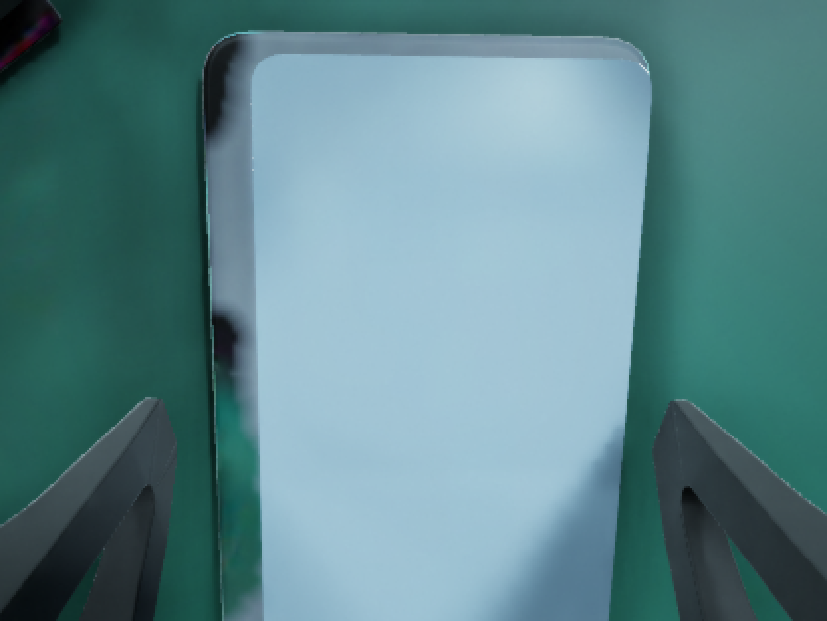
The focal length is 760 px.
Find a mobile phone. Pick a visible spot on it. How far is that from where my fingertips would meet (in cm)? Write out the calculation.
Where the fingertips would meet: pixel (415, 421), depth ≈ 13.6 cm
Mobile phone: pixel (415, 620), depth ≈ 14.9 cm
Forward = object depth - fingertip depth = 14.9 - 13.6 = 1.3 cm
Right of the fingertips ≈ 0.0 cm
Down from the fingertips ≈ 4.0 cm
Total distance = √(forward² + right² + down²) = √(1.3² + 0.0² + 4.0²) = 4.2 cm
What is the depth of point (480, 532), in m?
0.145
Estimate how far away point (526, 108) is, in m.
0.129
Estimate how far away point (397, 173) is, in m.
0.131
